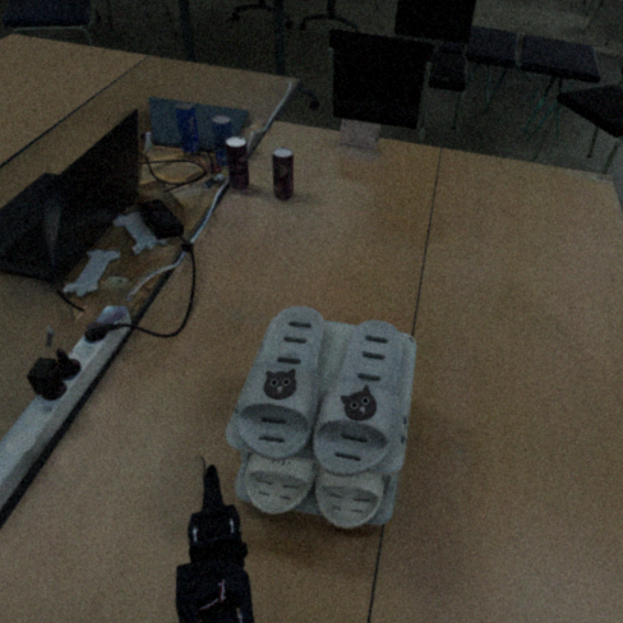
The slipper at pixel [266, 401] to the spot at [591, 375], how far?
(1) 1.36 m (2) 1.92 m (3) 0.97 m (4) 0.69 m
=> 4
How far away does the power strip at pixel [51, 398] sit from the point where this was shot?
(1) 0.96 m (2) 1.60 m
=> 1
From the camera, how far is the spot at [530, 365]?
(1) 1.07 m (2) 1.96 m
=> 1
